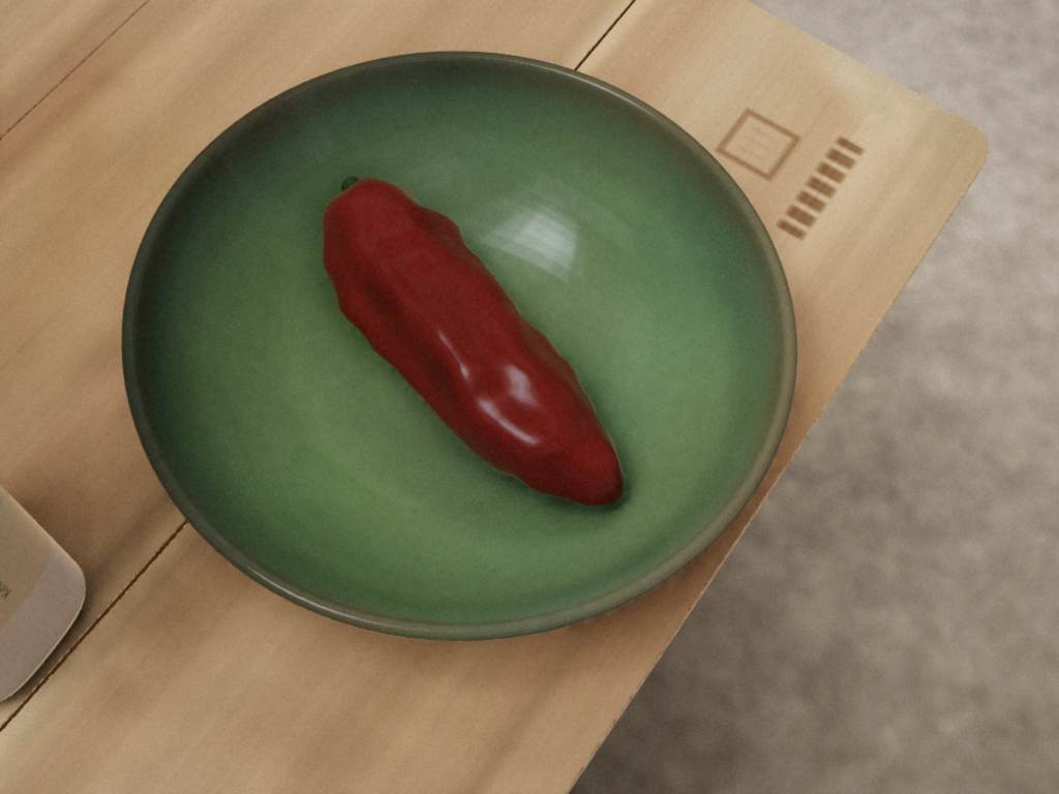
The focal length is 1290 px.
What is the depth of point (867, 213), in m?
0.477
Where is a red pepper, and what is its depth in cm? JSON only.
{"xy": [519, 418], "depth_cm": 39.0}
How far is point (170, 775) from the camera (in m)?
0.385
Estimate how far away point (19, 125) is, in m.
0.484
